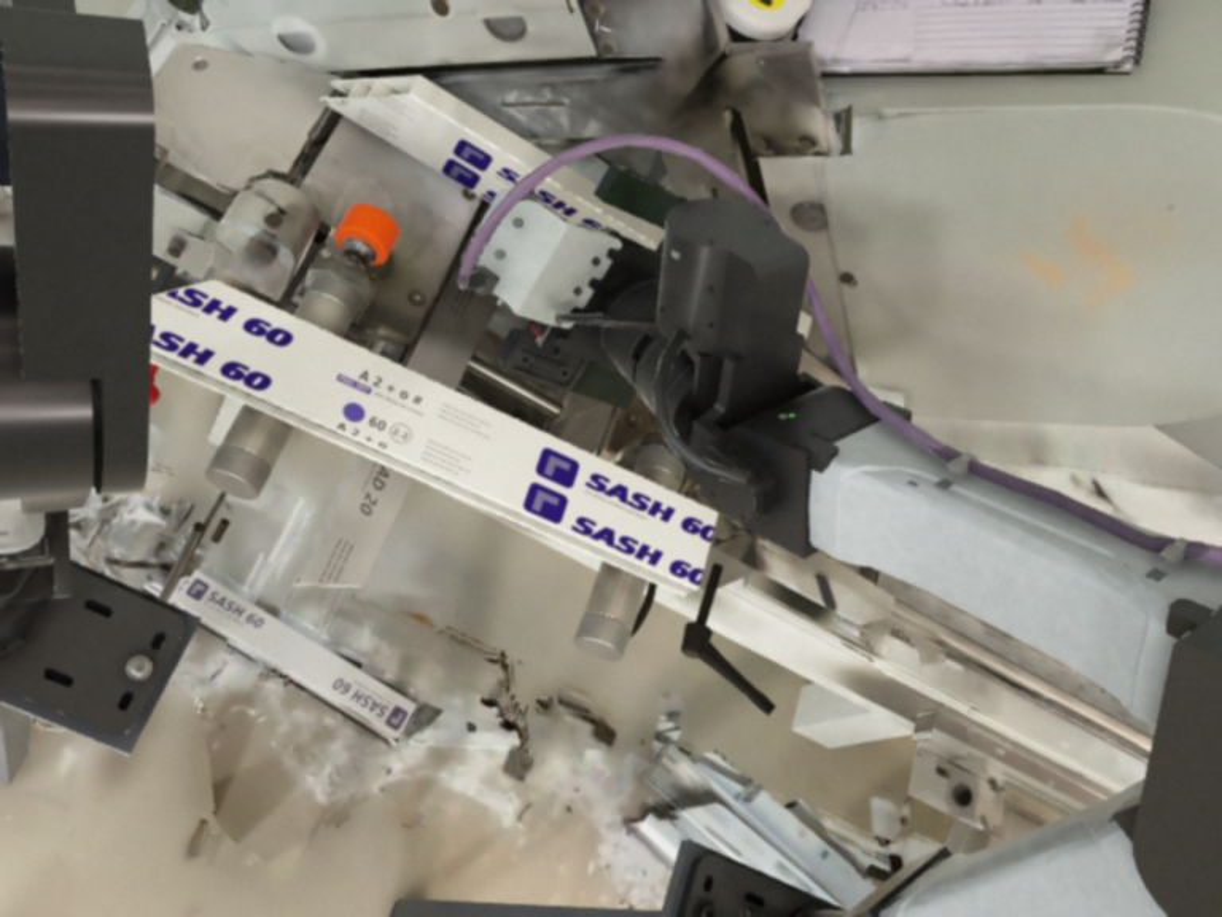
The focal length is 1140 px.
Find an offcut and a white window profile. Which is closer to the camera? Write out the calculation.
Offcut: pixel (242, 621), depth ~ 152.9 cm
White window profile: pixel (465, 433), depth ~ 69.0 cm
Depths: 69.0 < 152.9
Closer: white window profile
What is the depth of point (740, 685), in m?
0.99
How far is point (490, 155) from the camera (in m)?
0.79
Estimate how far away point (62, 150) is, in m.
0.22
